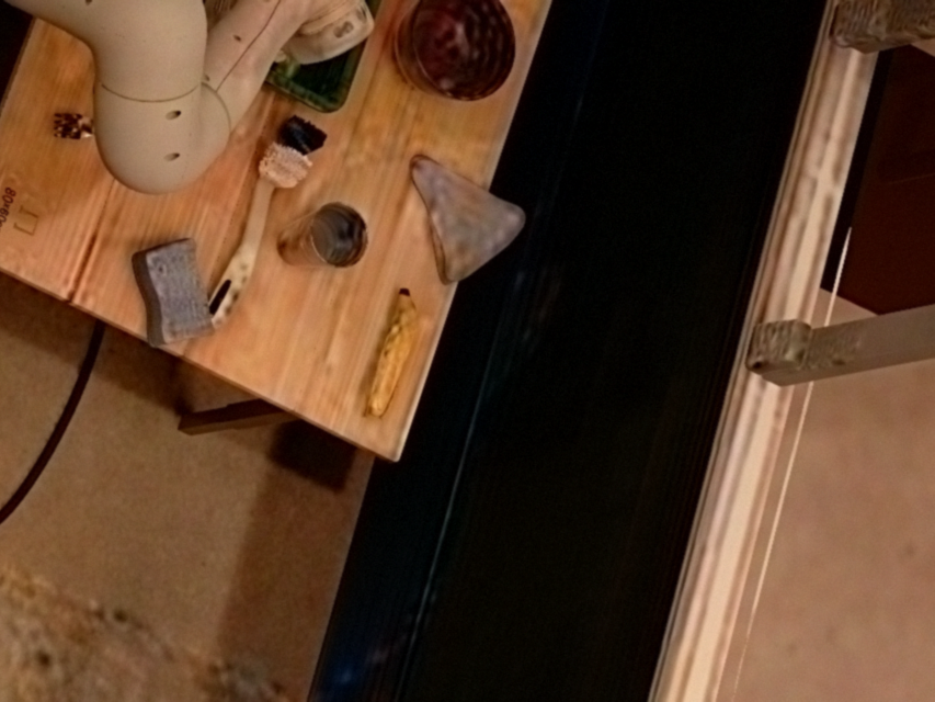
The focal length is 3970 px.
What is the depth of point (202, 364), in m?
4.41
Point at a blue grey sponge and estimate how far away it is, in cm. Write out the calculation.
Position in the image: (174, 318)
Edges: (161, 243), (182, 339)
Apparent span = √((182 − 161)² + (339 − 243)²) = 98 px
Real span ≈ 10.8 cm
Depth = focal length × real span / apparent span = 3970 × 10.8 / 98 = 437.5 cm
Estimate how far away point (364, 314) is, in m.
4.52
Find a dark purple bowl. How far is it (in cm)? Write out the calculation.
Position in the image: (444, 68)
Edges: (395, 50), (515, 50)
Apparent span = 515 − 395 = 120 px
Real span ≈ 14.1 cm
Depth = focal length × real span / apparent span = 3970 × 14.1 / 120 = 466.5 cm
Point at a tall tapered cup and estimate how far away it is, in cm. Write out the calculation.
Position in the image: (348, 238)
Edges: (322, 207), (322, 267)
Apparent span = 267 − 207 = 60 px
Real span ≈ 6.9 cm
Depth = focal length × real span / apparent span = 3970 × 6.9 / 60 = 456.6 cm
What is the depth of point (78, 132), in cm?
435.1
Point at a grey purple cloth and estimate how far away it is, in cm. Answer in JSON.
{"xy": [462, 219], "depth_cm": 458.7}
